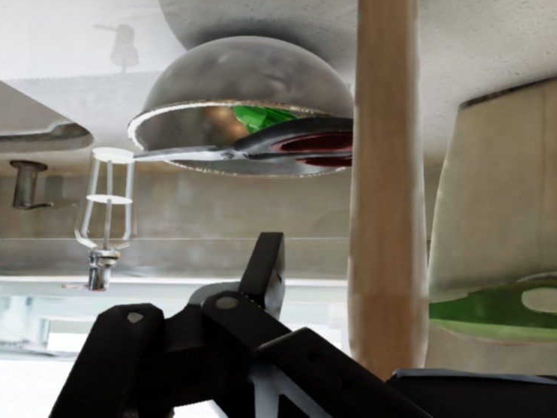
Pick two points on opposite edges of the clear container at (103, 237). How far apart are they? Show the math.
Real size ≈ 19.0 cm
Endpoints: (92, 291), (122, 149)
Size in pixels = √((122 - 92)² + (291 - 149)²) = 145 px
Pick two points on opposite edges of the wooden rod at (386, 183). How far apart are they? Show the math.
Real size ≈ 3.5 cm
Endpoints: (351, 183), (424, 183)
Size in pixels = 424 - 351 = 73 px
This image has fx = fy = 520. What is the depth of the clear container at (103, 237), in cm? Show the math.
Depth = focal length · real size / size in pixels = 520 · 19.0 / 145 = 68.1 cm
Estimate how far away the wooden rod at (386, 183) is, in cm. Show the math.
Depth = focal length · real size / size in pixels = 520 · 3.5 / 73 = 24.9 cm
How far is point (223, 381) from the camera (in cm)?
11.5
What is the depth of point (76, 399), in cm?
8.8
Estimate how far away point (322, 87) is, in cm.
37.2
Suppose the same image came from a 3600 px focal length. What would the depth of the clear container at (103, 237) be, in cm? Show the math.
Depth = focal length · real size / size in pixels = 3600 · 19.0 / 145 = 471.7 cm
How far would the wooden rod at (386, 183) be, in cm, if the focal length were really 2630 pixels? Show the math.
Depth = focal length · real size / size in pixels = 2630 · 3.5 / 73 = 126.1 cm
